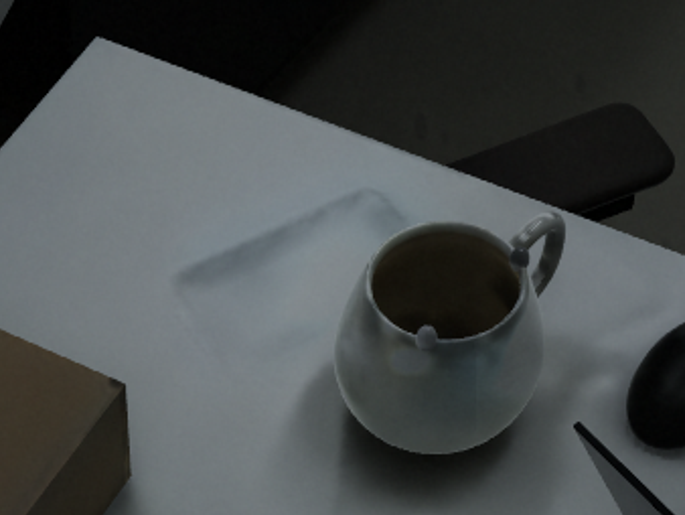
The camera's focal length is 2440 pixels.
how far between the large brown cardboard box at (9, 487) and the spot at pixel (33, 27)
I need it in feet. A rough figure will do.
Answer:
4
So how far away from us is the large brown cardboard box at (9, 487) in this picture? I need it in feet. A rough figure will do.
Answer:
4
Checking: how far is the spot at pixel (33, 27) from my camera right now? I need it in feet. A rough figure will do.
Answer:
8
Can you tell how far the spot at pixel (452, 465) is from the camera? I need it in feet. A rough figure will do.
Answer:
4
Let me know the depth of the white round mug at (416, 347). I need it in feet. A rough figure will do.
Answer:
4
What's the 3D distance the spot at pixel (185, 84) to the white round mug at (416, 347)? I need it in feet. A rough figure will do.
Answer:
1
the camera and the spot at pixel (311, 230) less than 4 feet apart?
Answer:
No
